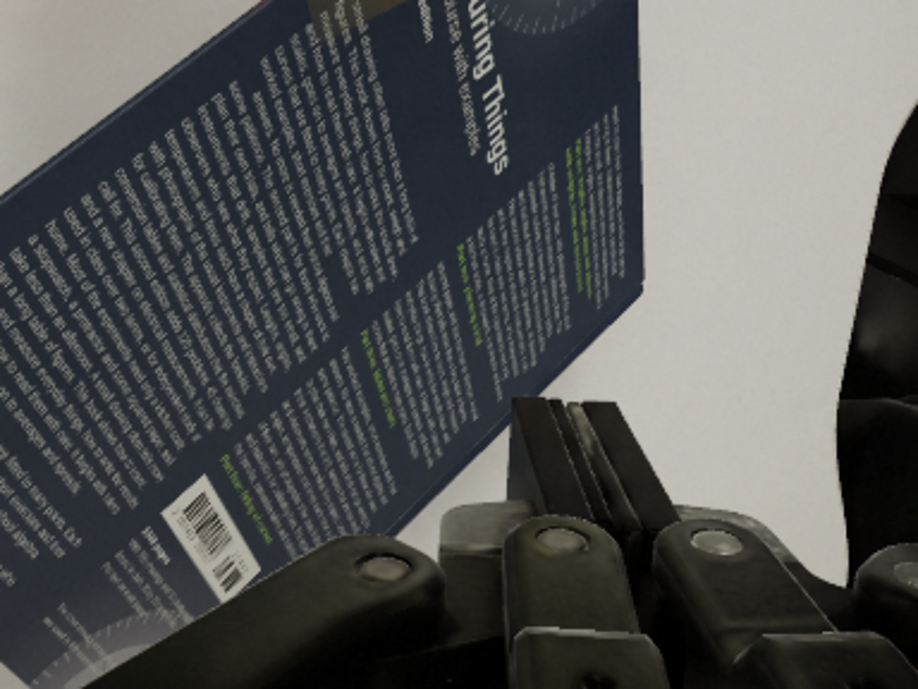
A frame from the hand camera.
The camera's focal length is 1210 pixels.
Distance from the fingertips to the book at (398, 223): 14.6 cm.
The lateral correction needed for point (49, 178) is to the left.
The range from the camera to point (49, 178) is 22.1 cm.
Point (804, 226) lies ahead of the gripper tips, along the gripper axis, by 36.1 cm.
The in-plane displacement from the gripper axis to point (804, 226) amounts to 17.0 cm right and 6.1 cm down.
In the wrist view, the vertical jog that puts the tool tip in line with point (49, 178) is 2.6 cm up.
